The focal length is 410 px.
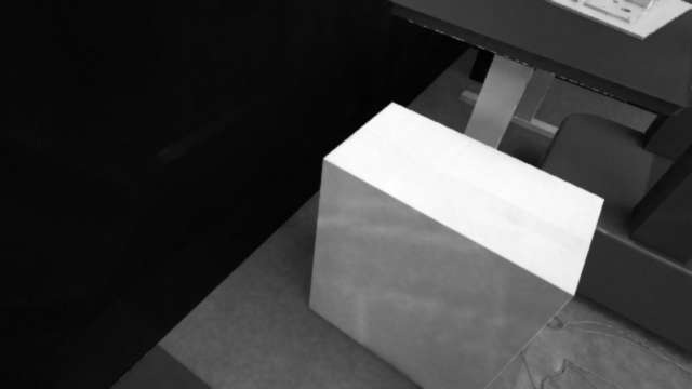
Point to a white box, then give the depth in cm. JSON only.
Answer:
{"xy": [471, 256], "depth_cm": 71.5}

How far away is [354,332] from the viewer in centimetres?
112.4

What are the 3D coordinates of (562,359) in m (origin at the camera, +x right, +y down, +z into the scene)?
(0.620, 0.472, 1.178)

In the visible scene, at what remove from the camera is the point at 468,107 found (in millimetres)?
2080

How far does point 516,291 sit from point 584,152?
2.967ft

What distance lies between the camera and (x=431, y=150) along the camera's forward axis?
2.796ft

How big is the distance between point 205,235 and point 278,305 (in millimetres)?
339

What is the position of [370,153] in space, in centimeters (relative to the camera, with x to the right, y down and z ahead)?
(4.9, -8.1, 82.2)

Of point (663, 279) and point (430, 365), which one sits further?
point (663, 279)

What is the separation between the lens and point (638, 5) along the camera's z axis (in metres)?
1.019

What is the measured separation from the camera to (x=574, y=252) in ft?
2.293

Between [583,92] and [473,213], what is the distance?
6.701ft

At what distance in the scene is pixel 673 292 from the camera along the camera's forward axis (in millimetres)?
1111

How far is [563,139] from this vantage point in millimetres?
1424

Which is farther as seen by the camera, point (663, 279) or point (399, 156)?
point (663, 279)

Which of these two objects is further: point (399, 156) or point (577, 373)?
point (577, 373)

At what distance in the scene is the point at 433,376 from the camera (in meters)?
1.013

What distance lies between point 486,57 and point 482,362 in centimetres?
174.9
